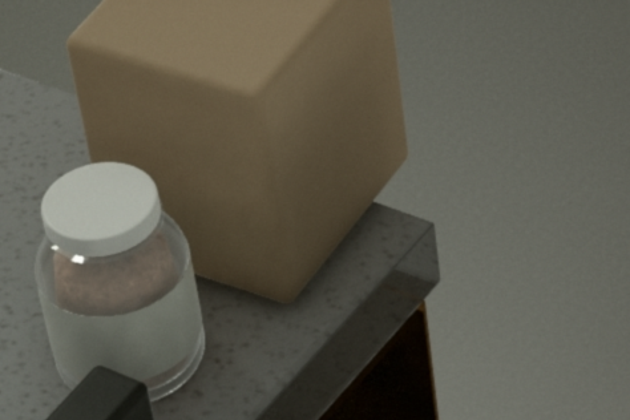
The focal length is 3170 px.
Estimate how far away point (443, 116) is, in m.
2.67
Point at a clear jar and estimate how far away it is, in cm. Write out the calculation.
Pixel: (108, 229)
Edge pixels: (40, 297), (192, 269)
Apparent size = √((192 − 40)² + (297 − 269)²) = 155 px
Real size ≈ 5.9 cm
Distance from the camera = focal length × real size ÷ apparent size = 3170 × 5.9 ÷ 155 = 120.7 cm
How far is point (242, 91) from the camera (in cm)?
119.6
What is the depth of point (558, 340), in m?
2.46
